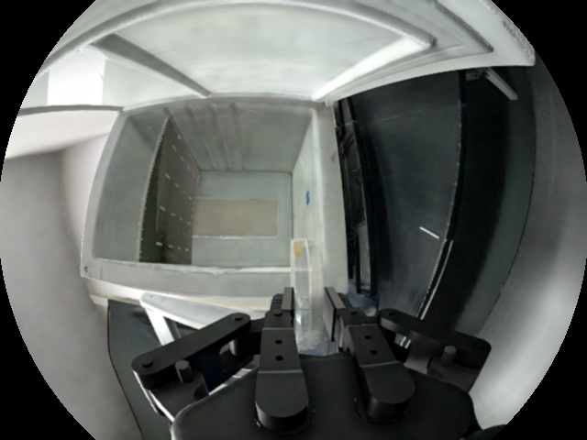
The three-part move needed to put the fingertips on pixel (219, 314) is 122mm left, 93mm down and 140mm forward.
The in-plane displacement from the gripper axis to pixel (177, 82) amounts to 131mm left and 198mm up.
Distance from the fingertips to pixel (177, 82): 239mm.
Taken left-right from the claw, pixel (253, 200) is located 118mm left.
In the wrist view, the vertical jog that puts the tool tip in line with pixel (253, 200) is 94mm up.
